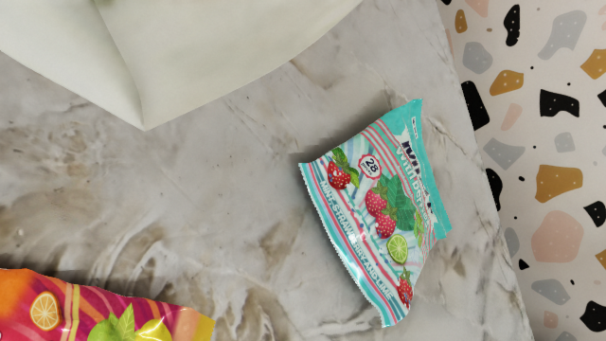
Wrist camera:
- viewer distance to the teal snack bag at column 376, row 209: 42.4 cm.
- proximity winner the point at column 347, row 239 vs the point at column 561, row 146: The point at column 347, row 239.
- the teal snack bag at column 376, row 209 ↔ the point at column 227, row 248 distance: 12.3 cm.
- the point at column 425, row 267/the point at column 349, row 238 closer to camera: The point at column 349, row 238.
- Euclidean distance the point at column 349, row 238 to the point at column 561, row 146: 34.7 cm.
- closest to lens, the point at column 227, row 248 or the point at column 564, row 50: The point at column 227, row 248.
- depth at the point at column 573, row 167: 63.4 cm.
